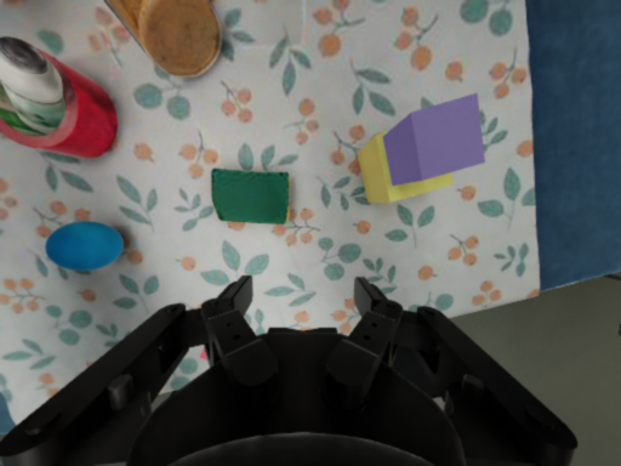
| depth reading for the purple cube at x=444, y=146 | 138mm |
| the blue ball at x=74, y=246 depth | 207mm |
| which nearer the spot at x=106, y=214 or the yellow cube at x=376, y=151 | the yellow cube at x=376, y=151 |
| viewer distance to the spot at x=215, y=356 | 77mm |
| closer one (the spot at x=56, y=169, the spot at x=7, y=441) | the spot at x=7, y=441 |
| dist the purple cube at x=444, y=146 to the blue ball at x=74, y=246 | 385mm |
